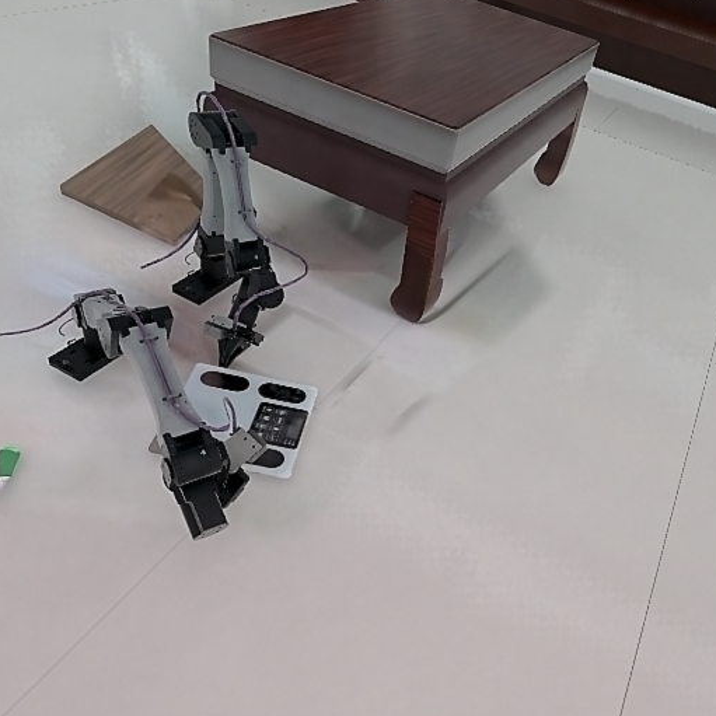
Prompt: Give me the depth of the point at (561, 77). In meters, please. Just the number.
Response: 1.90

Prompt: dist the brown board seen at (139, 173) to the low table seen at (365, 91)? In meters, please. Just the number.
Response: 0.87

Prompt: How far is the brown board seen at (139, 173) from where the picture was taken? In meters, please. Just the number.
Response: 2.00

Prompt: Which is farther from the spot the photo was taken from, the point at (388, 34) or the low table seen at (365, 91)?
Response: point at (388, 34)

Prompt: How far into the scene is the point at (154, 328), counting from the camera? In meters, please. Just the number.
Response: 1.01

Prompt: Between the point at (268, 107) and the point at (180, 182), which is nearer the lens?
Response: point at (268, 107)

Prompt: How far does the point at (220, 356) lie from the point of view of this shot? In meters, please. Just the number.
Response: 1.41

